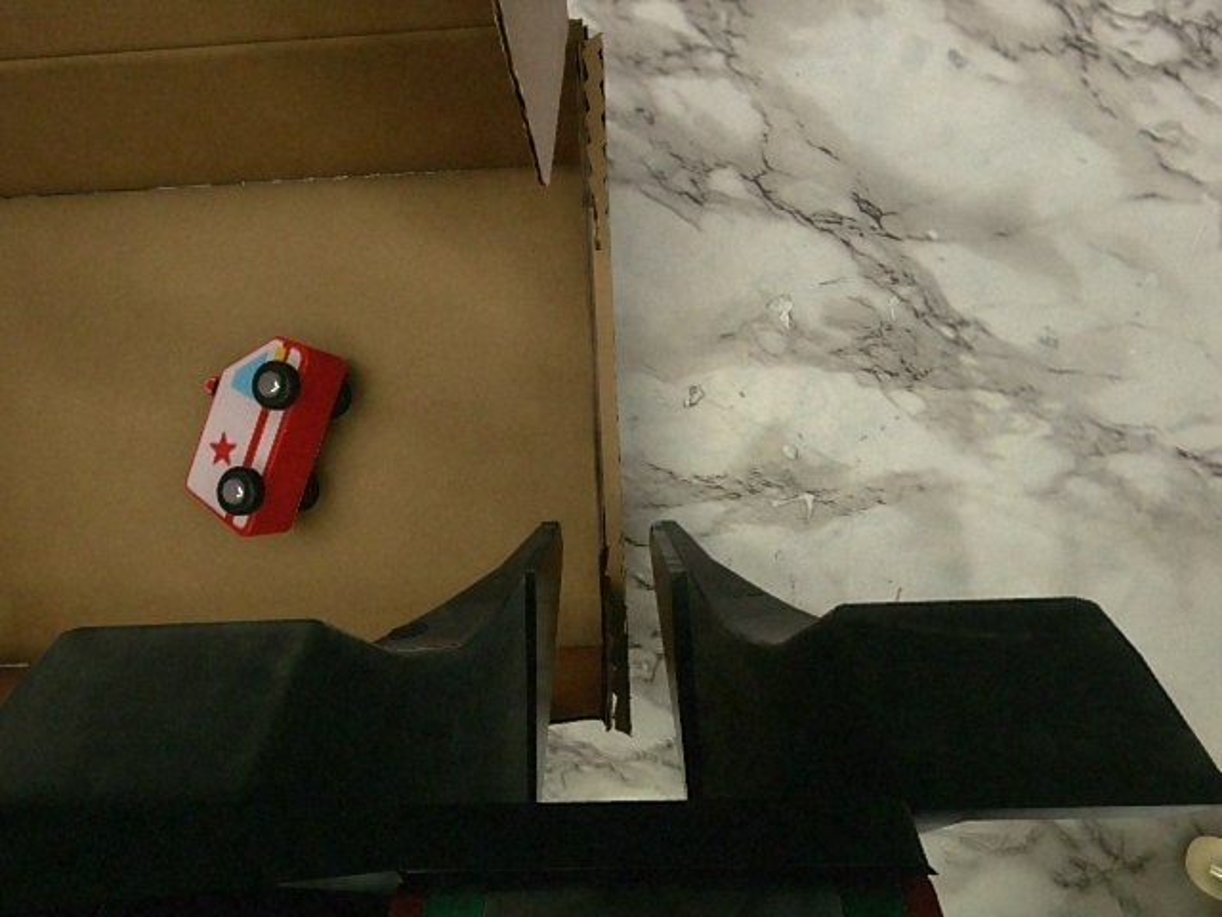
- the red toy car maximum length: 6.7 cm
- estimated depth of the red toy car: 16.7 cm
